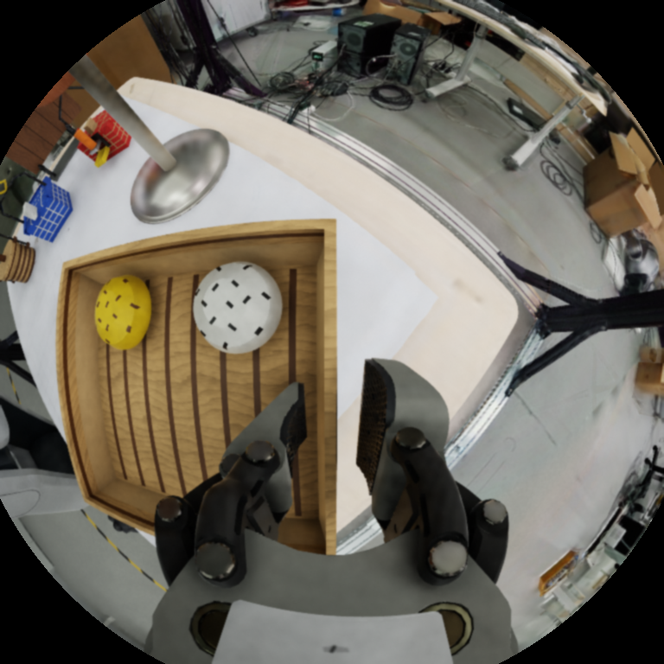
Prompt: Let me check the distance from the blue basket at pixel (67, 211) to the white speckled ball at pixel (232, 302). Answer in cm. Use a full sentence.
Response: distance from the blue basket at pixel (67, 211) to the white speckled ball at pixel (232, 302) is roughly 44.7 cm

Prompt: camera to the white speckled ball at pixel (232, 302) distance pls
Answer in cm. Use a full sentence.
Response: The camera is separated from the white speckled ball at pixel (232, 302) by 10.9 cm.

Prompt: From where this photo was taken, how far away is the steel stand at pixel (191, 167)? Answer in cm. Use a full sentence.
Response: The image puts the steel stand at pixel (191, 167) at a depth of 22.0 cm.

Prompt: Depth estimate for the blue basket at pixel (67, 211), please. Answer in cm. Use a full sentence.
Response: The blue basket at pixel (67, 211) lies at roughly 22.4 cm from the camera.

